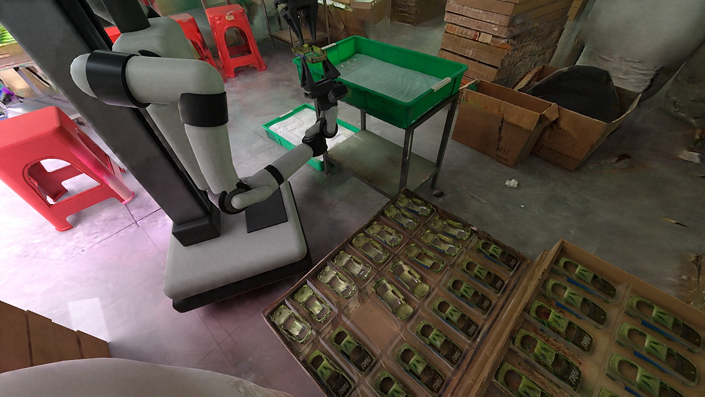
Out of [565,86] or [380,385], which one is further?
[565,86]

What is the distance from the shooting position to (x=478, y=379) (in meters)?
0.54

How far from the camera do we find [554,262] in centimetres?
68.5

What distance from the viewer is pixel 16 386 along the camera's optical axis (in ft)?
0.66

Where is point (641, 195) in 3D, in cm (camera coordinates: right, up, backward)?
(135.9, 1.4, -126.7)

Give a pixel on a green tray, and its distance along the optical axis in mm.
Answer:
(454, 76), 896 mm

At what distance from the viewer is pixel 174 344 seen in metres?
0.92

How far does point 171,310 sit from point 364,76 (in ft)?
3.81

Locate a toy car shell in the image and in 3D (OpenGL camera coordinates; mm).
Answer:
(649, 379), at (542, -329, -492)

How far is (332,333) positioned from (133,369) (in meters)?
0.53

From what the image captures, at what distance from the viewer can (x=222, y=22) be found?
2140 millimetres

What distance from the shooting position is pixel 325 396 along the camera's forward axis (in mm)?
615

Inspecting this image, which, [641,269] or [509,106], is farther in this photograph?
[509,106]

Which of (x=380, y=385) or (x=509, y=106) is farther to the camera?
(x=509, y=106)

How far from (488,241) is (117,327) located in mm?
1322

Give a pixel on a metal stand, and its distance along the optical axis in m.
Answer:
(373,150), 1.369 m

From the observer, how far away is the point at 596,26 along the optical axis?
165.9 centimetres

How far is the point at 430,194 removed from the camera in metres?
1.33

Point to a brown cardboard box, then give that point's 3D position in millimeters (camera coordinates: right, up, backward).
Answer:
(498,108), at (717, 443, -1329)

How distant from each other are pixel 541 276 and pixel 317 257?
2.532 feet

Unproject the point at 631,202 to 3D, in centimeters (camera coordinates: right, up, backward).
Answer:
(128.3, -1.9, -124.1)

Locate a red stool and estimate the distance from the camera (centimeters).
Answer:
[31,145], 107.0 centimeters
